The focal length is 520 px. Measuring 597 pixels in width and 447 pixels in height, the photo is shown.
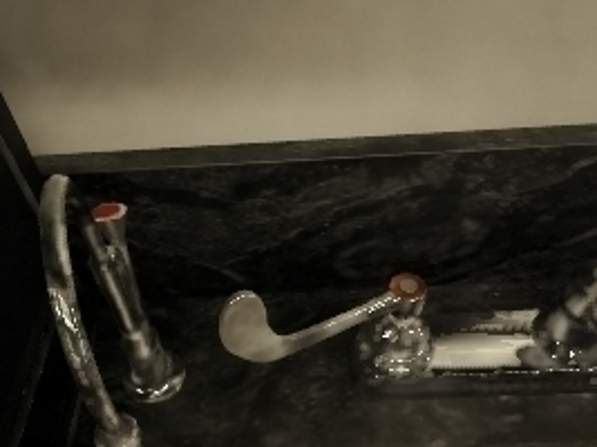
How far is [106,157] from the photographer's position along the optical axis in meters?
0.29

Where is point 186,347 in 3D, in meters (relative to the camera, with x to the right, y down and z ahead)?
(-0.072, 0.080, 0.317)

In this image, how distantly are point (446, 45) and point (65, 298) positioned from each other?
0.21 meters

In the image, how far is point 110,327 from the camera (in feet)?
1.08

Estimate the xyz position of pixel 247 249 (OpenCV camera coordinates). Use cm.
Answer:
(-3.3, 2.0, 32.1)

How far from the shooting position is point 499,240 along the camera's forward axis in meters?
0.33

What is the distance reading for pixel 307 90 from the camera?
10.95 inches

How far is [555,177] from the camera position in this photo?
29.9cm

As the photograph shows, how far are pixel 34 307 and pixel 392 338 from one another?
179mm

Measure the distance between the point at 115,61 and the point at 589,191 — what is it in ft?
0.83

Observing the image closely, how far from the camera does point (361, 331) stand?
0.30 meters

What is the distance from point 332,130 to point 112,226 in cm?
12.3

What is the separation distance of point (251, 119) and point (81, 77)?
0.271ft

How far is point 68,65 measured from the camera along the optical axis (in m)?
0.26

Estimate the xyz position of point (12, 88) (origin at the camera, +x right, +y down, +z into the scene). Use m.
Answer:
(-0.139, -0.060, 0.268)

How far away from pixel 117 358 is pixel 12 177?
0.421ft

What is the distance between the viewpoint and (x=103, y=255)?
228 mm

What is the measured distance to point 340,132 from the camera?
0.964 ft
